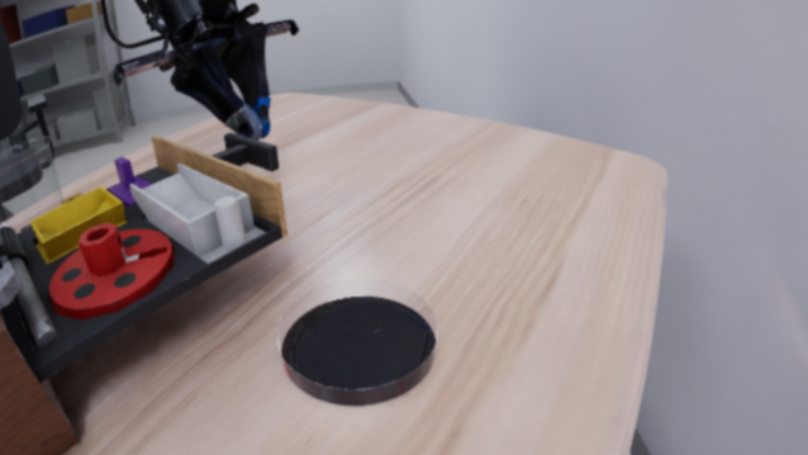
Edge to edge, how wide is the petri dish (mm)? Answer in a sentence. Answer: The real-world width of the petri dish is close to 89 millimeters.
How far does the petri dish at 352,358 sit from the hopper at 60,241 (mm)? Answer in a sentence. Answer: A string stretched from the hopper at 60,241 to the petri dish at 352,358 would measure 197 millimeters.
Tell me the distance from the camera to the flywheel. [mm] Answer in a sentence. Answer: Looking through the camera, the flywheel is about 217 millimeters away.
